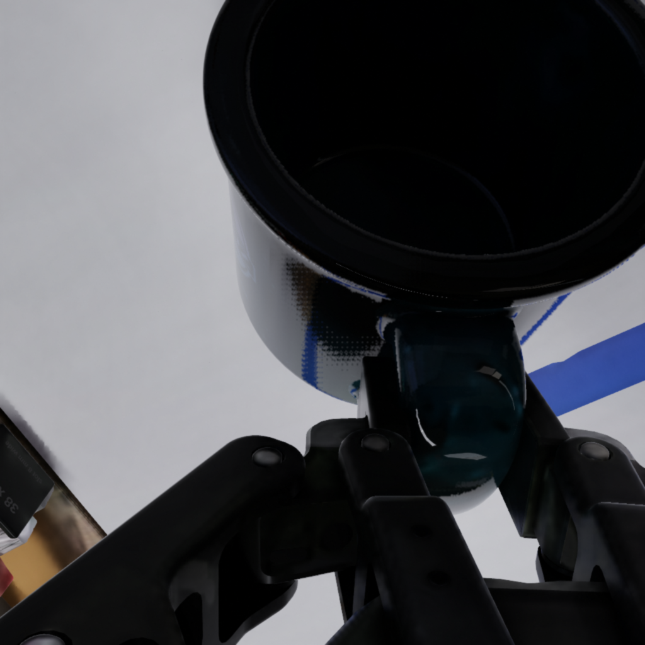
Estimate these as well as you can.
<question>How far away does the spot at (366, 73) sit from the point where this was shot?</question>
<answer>approximately 21.0 centimetres</answer>
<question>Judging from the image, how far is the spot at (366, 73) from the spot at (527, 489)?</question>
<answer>approximately 12.8 centimetres</answer>
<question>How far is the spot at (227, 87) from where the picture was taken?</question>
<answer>approximately 14.9 centimetres</answer>
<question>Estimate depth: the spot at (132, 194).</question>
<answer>approximately 28.2 centimetres</answer>
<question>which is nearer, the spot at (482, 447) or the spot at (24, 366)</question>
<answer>the spot at (482, 447)</answer>
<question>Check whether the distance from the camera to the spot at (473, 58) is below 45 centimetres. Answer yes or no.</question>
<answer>yes</answer>
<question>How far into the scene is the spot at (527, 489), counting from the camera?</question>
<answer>approximately 13.9 centimetres</answer>
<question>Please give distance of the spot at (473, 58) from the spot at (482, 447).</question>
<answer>approximately 11.4 centimetres</answer>
